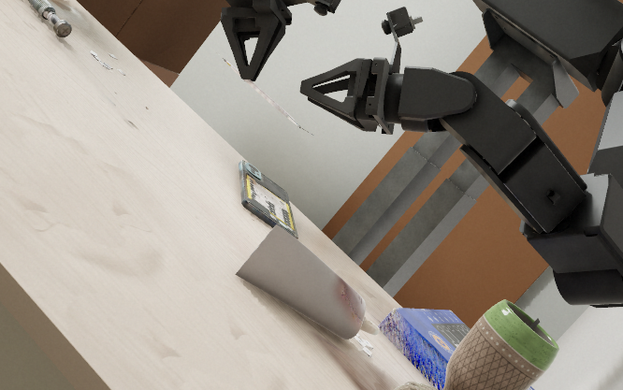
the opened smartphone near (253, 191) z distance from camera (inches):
35.1
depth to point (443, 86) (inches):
33.3
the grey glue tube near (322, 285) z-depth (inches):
26.3
